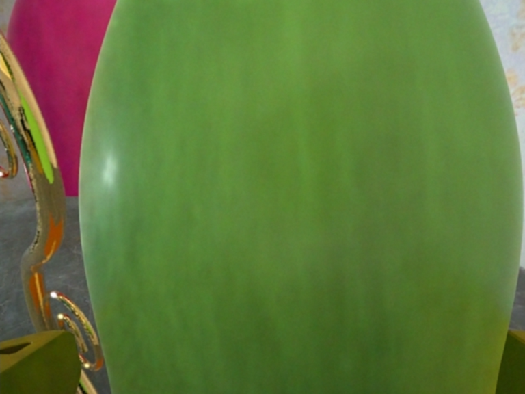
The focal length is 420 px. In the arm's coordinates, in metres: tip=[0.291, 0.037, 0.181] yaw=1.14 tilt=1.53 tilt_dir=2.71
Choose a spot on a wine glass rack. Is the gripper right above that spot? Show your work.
Wine glass rack: at (44, 180)
Spot straight below the gripper: below the image
Offset right in the image ~ -0.065 m
Offset up in the image ~ 0.034 m
Image right, in the arm's axes = (cos(yaw), sin(yaw)) = (cos(1.14), sin(1.14)) = (0.418, 0.909)
Image up, in the arm's axes = (-sin(yaw), cos(yaw)) = (-0.909, 0.418)
Move = offset right * image right + offset up * image up = -0.065 * (0.418, 0.909) + 0.034 * (-0.909, 0.418) = (-0.058, -0.045) m
New position = tip + move = (0.291, 0.037) + (-0.058, -0.045) = (0.233, -0.008) m
Distance to move = sqrt((-0.058)**2 + (-0.045)**2) = 0.073 m
Lined up (within 0.02 m)? 0.073 >= 0.02, so no
